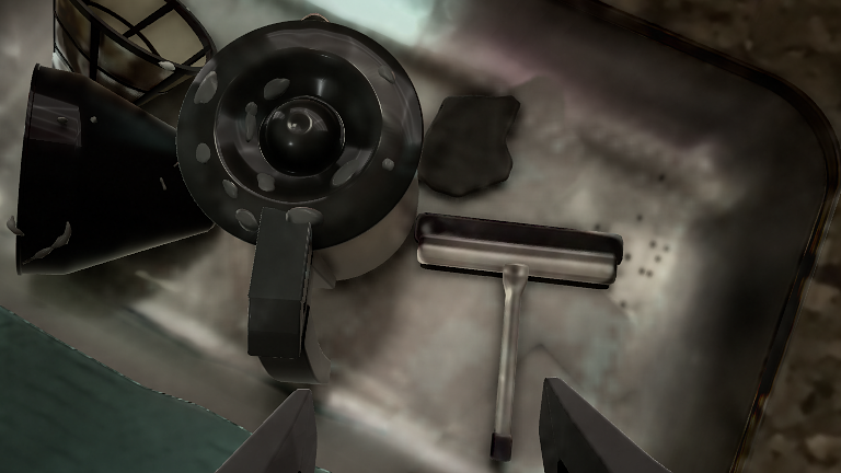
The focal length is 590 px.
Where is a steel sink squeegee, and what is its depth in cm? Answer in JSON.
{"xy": [517, 246], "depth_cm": 42.4}
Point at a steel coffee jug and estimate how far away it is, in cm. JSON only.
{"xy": [252, 149], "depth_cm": 32.2}
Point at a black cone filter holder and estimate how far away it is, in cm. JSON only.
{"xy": [124, 152], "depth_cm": 35.5}
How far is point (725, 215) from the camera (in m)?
0.421
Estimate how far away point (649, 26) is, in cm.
34.3
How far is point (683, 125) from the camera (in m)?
0.410
